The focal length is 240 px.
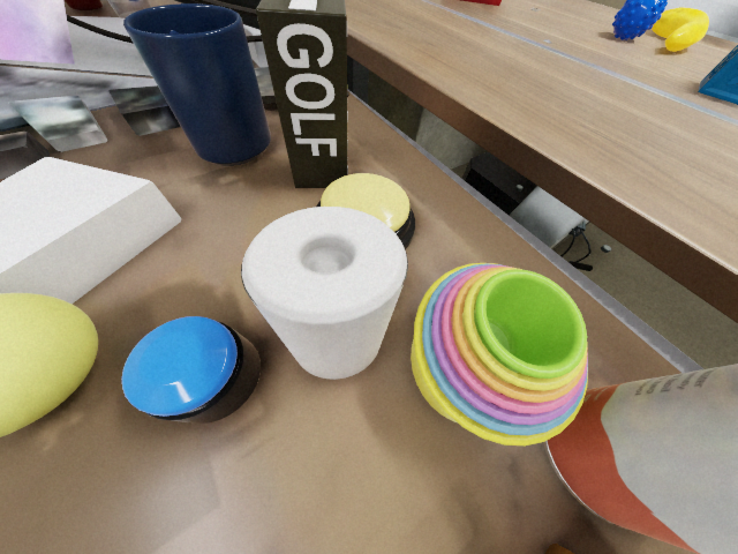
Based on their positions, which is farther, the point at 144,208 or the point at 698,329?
the point at 698,329

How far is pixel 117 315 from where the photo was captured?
160mm

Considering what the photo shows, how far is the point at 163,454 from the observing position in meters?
0.124

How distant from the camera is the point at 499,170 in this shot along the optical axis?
1.273m

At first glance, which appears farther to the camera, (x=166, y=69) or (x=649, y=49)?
(x=649, y=49)

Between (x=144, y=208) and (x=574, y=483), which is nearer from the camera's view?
(x=574, y=483)

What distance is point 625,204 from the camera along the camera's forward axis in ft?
0.587

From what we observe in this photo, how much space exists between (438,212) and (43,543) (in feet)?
0.994

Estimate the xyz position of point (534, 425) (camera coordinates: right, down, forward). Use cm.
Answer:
(6.8, 6.1, 10.0)

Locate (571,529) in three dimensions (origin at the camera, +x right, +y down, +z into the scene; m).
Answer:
(0.100, 0.125, 0.120)

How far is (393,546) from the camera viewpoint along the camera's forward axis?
0.112 meters

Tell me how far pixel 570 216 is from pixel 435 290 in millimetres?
1027

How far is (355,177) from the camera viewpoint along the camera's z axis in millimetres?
202

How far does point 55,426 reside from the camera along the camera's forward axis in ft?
0.417

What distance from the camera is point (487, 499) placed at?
124 millimetres

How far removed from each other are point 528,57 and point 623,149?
22.9cm

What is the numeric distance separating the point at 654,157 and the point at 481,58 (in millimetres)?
240
